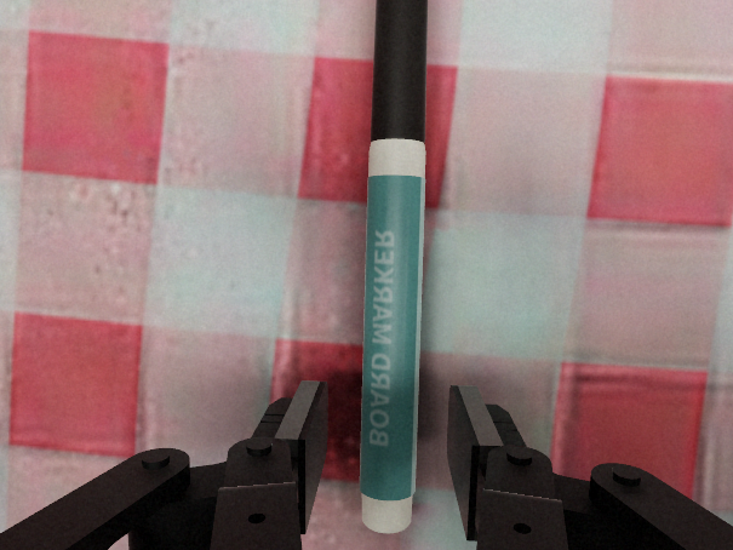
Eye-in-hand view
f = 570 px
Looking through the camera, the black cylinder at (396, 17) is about 0.148 m away.
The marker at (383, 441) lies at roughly 0.153 m from the camera.
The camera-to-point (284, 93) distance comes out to 0.165 m.
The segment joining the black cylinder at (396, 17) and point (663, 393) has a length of 0.128 m.
